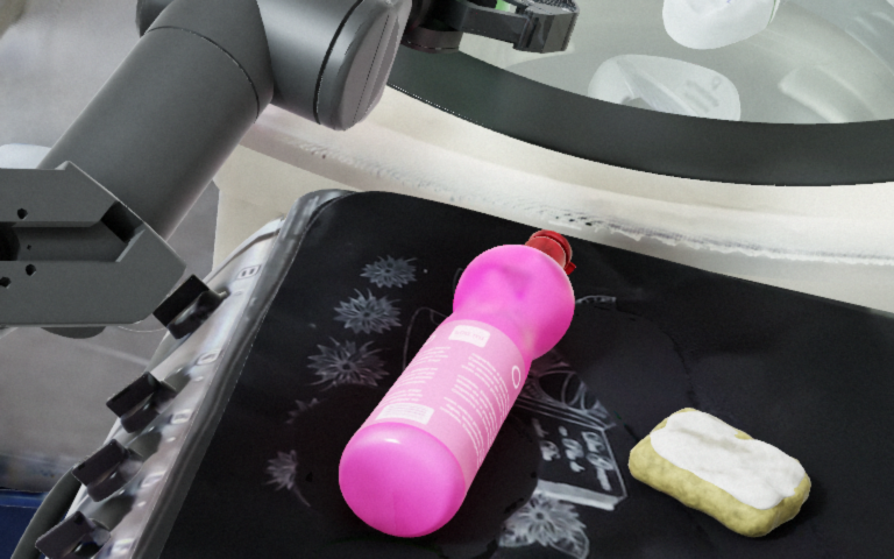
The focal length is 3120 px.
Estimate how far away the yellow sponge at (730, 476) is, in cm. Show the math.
Physical span ≈ 9.5 cm
Endpoints: (649, 433), (798, 512)
Span in pixels = sqrt((798 - 649)^2 + (512 - 433)^2) = 169 px
Depth = focal length * physical span / span in pixels = 3120 * 9.5 / 169 = 175.4 cm
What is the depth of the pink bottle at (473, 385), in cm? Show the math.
Physical span ≈ 6.0 cm
Endpoints: (420, 350), (509, 409)
Span in pixels = sqrt((509 - 420)^2 + (409 - 350)^2) = 107 px
Depth = focal length * physical span / span in pixels = 3120 * 6.0 / 107 = 175.0 cm
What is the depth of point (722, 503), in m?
1.74
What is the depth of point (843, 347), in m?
1.91
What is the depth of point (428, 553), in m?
1.70
